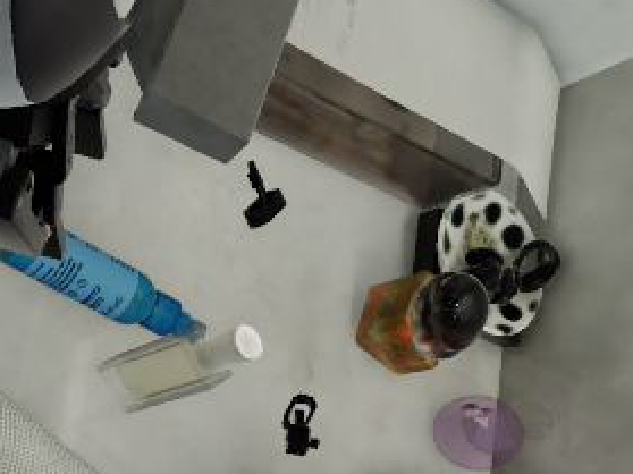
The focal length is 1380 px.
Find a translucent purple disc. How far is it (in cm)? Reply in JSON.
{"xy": [479, 432], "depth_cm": 88.0}
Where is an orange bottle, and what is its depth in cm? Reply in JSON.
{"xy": [380, 320], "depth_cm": 86.6}
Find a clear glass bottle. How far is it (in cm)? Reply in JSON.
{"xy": [175, 354], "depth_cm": 70.2}
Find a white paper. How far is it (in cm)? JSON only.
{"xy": [382, 10], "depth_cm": 83.6}
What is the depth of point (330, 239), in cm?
88.1
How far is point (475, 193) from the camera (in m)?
0.92
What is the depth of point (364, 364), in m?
0.88
